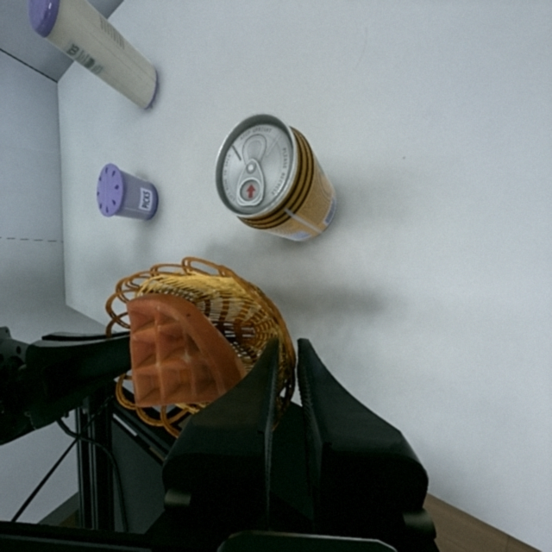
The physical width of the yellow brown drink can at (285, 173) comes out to 5.9 cm.
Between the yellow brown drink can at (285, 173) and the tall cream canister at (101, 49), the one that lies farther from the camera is the tall cream canister.
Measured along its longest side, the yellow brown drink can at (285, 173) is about 10.0 cm.
